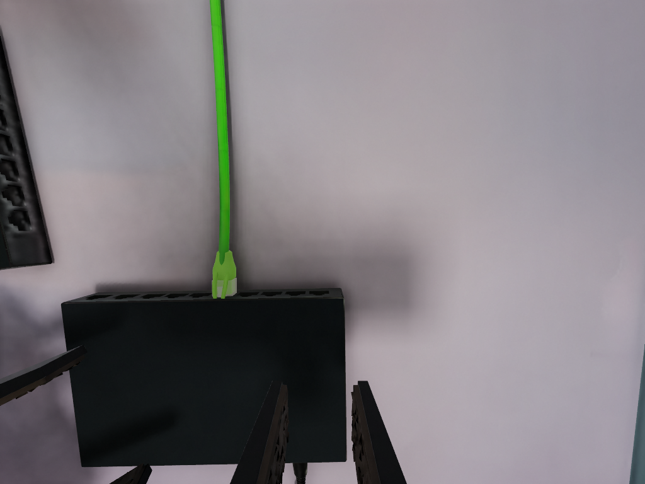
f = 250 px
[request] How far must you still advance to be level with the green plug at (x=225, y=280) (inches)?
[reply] 1.6 inches
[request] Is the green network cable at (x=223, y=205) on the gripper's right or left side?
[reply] Left
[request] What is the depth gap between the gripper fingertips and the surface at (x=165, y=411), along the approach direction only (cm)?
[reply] 3.9 centimeters
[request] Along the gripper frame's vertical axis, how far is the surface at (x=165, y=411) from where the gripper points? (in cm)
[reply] 3.1 centimeters down
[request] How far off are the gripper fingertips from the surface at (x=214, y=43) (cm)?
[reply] 19.2 centimeters
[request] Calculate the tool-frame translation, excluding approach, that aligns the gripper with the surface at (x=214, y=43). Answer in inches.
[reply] 2.3 inches left and 7.0 inches up
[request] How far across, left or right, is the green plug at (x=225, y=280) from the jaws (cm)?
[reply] 5.4 centimeters left
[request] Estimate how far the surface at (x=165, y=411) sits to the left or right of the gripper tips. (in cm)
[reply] 9.0 centimeters left
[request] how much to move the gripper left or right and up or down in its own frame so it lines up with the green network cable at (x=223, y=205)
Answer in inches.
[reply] 2.2 inches left and 3.5 inches up
